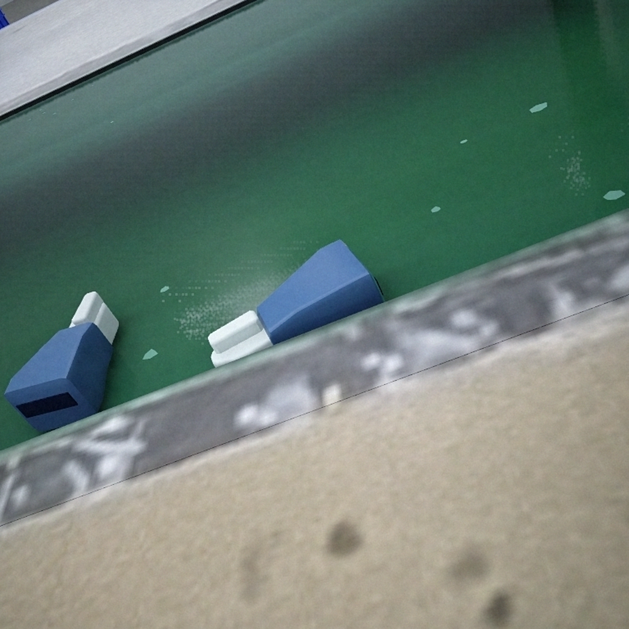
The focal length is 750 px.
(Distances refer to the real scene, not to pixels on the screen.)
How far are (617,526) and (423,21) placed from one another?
1.001 ft

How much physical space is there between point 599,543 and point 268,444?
7.7 centimetres

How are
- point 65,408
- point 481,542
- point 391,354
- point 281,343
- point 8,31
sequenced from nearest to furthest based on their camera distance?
point 481,542 → point 391,354 → point 281,343 → point 65,408 → point 8,31

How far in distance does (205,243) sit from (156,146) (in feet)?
0.418

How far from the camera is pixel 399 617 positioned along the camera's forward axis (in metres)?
0.129

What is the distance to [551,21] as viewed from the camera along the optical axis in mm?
312

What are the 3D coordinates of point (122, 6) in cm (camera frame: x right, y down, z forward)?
(-18.3, -29.3, 71.0)

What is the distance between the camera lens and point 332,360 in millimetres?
187

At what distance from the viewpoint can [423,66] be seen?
329 millimetres

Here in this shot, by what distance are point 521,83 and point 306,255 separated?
4.29 inches

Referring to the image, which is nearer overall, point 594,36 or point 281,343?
point 281,343

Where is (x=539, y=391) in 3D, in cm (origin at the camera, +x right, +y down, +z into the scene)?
(4.6, 1.6, 15.4)

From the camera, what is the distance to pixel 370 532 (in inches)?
5.67

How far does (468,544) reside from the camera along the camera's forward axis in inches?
5.27

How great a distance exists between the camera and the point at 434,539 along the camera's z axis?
0.137m

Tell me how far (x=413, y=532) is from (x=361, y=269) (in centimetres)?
7.9

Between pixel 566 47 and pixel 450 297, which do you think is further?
pixel 566 47

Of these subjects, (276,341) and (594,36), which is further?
(594,36)

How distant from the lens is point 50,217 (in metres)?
0.373

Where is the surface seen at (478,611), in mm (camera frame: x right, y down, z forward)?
(27, 49, 124)

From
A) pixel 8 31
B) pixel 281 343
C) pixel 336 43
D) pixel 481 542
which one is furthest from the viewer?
pixel 8 31

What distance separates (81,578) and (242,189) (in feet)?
0.597

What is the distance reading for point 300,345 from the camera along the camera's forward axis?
0.644ft
